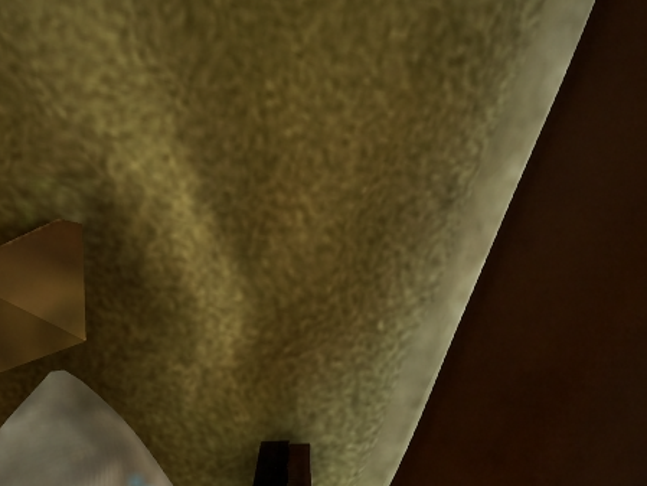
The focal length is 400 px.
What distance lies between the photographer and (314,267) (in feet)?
0.297

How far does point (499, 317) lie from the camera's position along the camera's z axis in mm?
107

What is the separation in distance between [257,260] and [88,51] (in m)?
0.051

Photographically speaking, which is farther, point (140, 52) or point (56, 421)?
point (56, 421)

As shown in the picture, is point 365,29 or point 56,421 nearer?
point 365,29

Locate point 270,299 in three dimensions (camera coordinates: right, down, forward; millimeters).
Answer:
(-12, 13, 92)

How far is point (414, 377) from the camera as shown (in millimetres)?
102

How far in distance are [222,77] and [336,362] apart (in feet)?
0.223

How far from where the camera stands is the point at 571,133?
0.092 meters

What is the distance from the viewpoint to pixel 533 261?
10.2 centimetres

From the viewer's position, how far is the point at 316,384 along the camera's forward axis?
98 mm

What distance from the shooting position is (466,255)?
9.4cm

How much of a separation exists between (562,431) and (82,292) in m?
0.133

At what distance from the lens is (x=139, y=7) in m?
0.071

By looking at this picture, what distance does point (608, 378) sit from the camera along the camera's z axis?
115 millimetres

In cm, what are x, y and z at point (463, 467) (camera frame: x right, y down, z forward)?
(4.2, 6.8, 12.4)

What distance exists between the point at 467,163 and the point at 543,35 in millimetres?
27

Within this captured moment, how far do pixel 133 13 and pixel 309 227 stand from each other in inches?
2.05

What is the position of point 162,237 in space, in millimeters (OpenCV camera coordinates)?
(-36, -1, 87)

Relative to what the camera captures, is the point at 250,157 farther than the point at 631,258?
No
